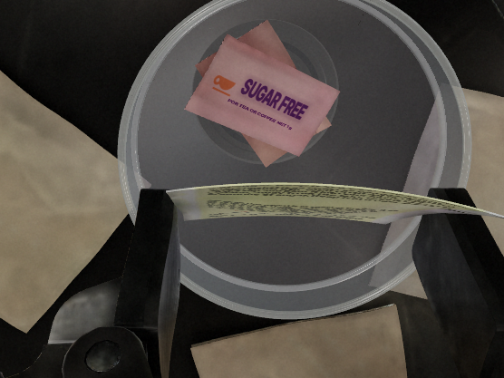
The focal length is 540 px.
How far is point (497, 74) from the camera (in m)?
0.245
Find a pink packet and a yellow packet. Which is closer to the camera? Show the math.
Pink packet: pixel (283, 119), depth: about 23.3 cm
Yellow packet: pixel (350, 208), depth: about 10.7 cm
Compare the depths: 10.7 < 23.3
Answer: yellow packet
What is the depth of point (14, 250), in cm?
26.6
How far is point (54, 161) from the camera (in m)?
0.254
